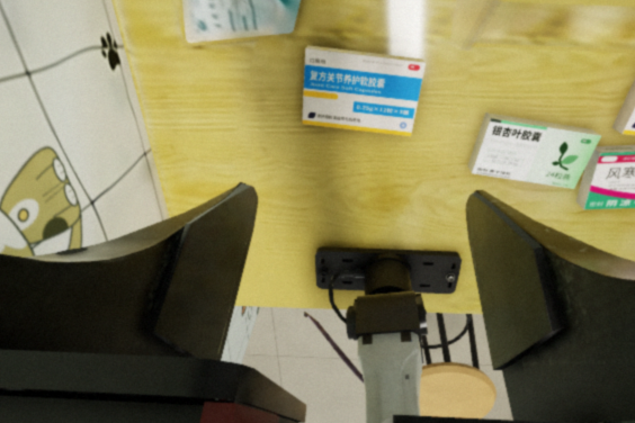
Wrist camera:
Prompt: Gripper tips nearest to the point at (325,68) or the point at (597,173)?
Response: The point at (325,68).

Prompt: In this image, how far are the gripper's fingertips from the point at (169,21)?
Response: 349 millimetres.

